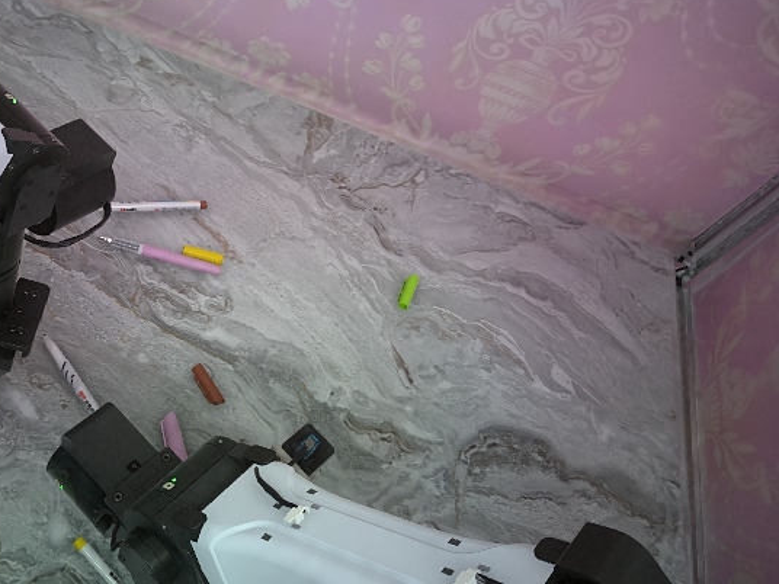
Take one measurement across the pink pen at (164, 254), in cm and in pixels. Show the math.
True size ≈ 12.4 cm
Endpoints: (97, 237), (220, 270)
Size in pixels = √((220 − 97)² + (270 − 237)²) = 127 px
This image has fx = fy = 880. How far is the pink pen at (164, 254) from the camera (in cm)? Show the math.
Distance = focal length × true size / size in pixels = 880 × 12.4 / 127 = 85.9 cm
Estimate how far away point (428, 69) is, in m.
1.004
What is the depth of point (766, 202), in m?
1.011
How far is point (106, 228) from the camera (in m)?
0.869
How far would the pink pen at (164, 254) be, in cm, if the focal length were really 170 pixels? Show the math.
Distance = focal length × true size / size in pixels = 170 × 12.4 / 127 = 16.6 cm
